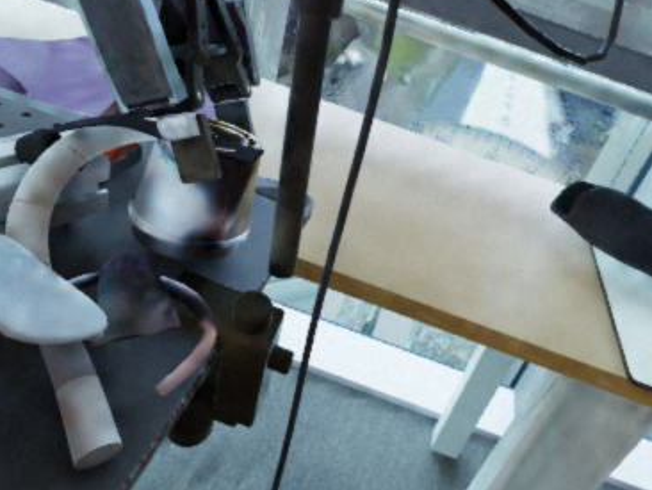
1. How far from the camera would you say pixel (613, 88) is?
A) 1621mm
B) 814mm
B) 814mm
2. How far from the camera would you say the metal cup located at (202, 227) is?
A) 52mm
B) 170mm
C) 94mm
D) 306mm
D) 306mm
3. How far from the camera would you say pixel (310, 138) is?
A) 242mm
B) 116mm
A) 242mm
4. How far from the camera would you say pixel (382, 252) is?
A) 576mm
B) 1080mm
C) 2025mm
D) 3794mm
A) 576mm
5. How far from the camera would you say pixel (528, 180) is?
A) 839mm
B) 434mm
A) 839mm
